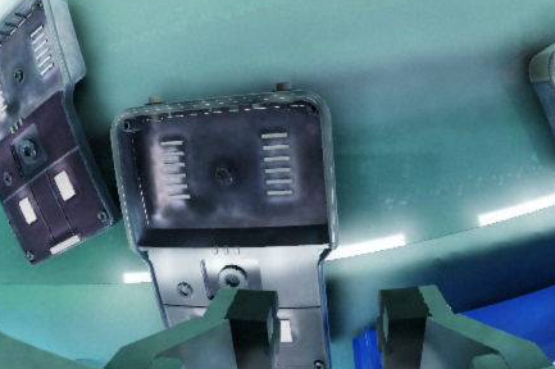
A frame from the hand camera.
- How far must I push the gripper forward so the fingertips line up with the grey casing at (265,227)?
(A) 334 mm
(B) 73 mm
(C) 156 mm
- (B)
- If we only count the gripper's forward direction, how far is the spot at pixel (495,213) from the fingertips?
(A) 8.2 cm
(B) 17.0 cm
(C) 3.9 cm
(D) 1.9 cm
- (A)
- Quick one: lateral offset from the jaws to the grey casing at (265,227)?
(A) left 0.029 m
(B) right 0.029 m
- (A)
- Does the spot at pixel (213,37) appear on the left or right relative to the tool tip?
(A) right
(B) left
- (B)
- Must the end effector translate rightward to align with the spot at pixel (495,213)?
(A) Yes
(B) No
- (A)
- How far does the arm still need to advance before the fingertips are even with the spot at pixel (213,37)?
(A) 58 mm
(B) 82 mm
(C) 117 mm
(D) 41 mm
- (B)
